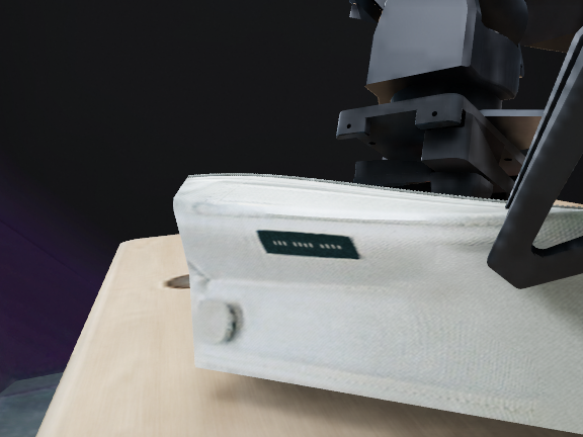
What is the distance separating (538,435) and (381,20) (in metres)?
0.213

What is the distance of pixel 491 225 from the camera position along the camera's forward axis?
19.0 centimetres

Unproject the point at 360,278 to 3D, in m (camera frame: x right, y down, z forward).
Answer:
(0.028, 0.025, 0.235)

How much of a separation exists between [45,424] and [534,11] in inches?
22.99

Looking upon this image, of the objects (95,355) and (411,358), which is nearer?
(411,358)

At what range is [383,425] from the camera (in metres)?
0.257

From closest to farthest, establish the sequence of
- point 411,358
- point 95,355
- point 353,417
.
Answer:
1. point 411,358
2. point 353,417
3. point 95,355

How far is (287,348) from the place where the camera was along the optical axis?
0.851ft

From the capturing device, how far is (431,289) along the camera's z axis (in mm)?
223

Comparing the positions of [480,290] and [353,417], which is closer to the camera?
[480,290]

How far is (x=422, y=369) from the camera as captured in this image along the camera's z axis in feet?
0.756

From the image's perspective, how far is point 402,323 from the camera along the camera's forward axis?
23.1 centimetres

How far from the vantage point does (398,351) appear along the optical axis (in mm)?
234

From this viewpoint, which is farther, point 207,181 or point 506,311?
point 207,181

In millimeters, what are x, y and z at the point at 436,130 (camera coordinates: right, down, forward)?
(65, -39, 257)

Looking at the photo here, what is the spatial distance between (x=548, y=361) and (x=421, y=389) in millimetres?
49

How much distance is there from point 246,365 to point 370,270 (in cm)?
8.5

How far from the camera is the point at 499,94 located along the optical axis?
0.288 meters

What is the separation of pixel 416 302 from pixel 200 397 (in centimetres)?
13.2

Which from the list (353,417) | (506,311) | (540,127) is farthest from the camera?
(353,417)

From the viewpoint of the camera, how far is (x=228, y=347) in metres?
0.276

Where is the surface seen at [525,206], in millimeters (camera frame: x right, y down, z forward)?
(72, -4, 179)

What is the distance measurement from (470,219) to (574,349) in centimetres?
6.1
